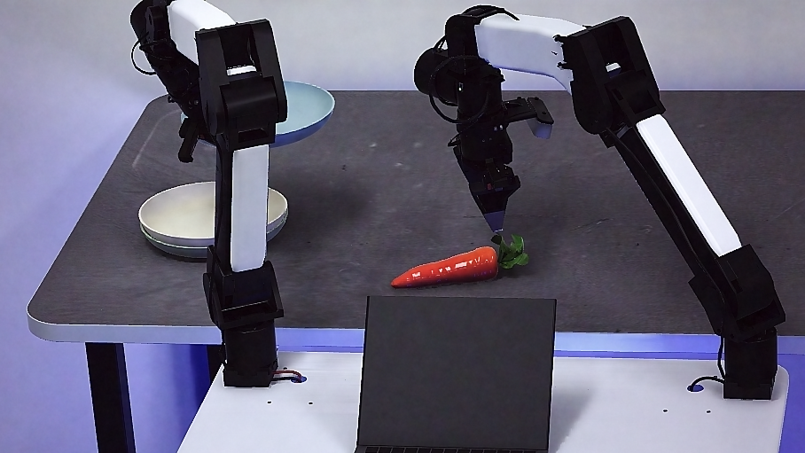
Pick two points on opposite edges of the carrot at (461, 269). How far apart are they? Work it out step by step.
Real span ≈ 14.6 cm
Edge pixels: (417, 288), (523, 243)
Span in pixels = √((523 − 417)² + (288 − 243)²) = 115 px
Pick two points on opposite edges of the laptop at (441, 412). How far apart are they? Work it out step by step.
Real span ≈ 22.0 cm
Edge pixels: (359, 408), (550, 418)
Span in pixels = √((550 − 359)² + (418 − 408)²) = 191 px
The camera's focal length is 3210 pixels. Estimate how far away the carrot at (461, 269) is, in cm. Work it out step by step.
Distance = focal length × real span / span in pixels = 3210 × 14.6 / 115 = 407.5 cm
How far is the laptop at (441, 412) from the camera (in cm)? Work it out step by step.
Distance = focal length × real span / span in pixels = 3210 × 22.0 / 191 = 369.7 cm
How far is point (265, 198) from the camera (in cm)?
370.9
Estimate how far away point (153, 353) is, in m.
4.909
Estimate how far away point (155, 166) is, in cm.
445.3
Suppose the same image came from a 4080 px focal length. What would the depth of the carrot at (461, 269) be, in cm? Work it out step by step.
Distance = focal length × real span / span in pixels = 4080 × 14.6 / 115 = 518.0 cm
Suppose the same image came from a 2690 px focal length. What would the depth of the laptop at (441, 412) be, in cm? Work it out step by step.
Distance = focal length × real span / span in pixels = 2690 × 22.0 / 191 = 309.8 cm
